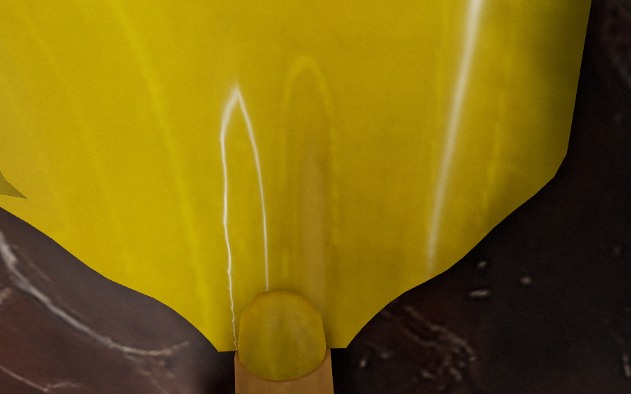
What's the depth of the point at (118, 130) in this frame?
a: 1.9 cm
b: 3.8 cm
c: 7.6 cm
c
If I'm looking through this camera, how far away is the point at (146, 140)?
a: 12.5 cm
b: 7.7 cm
b
Tell me if the point at (424, 81) is beyond 3 cm from the camera.
a: No
b: Yes
b
The point at (377, 269) — depth?
a: 8.4 cm
b: 4.5 cm
a
